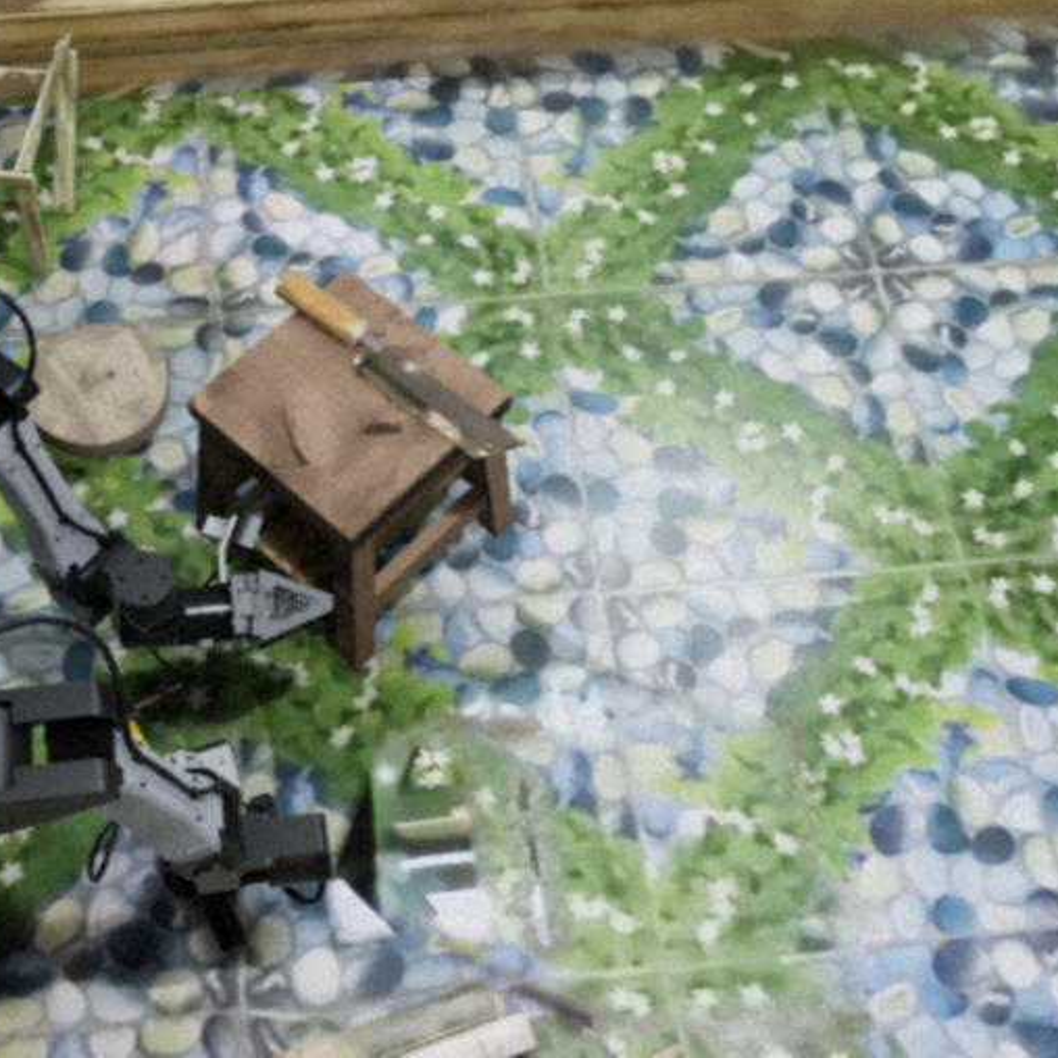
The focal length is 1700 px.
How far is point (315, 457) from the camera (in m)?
1.726
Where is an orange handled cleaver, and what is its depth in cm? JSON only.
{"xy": [344, 321], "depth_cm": 178.2}
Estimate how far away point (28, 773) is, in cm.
123.6
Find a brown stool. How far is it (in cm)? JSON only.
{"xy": [359, 486], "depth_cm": 170.8}
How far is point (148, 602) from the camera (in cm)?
155.2
